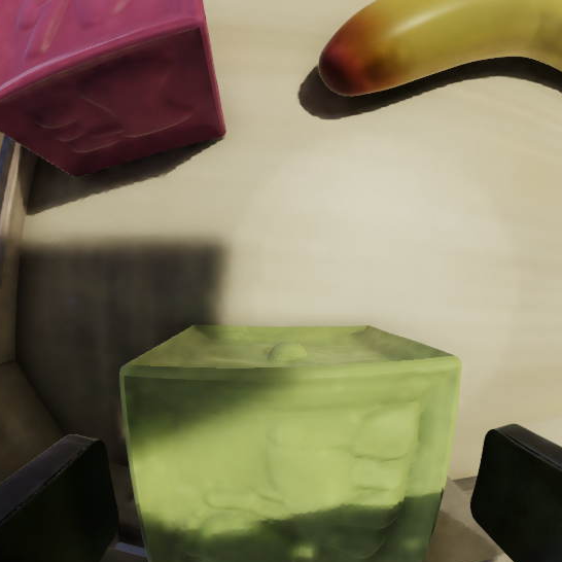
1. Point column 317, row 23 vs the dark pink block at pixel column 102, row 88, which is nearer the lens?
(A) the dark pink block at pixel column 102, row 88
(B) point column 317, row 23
A
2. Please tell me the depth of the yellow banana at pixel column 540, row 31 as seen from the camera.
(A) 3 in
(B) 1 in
A
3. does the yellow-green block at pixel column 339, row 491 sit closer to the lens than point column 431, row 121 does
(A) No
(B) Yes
B
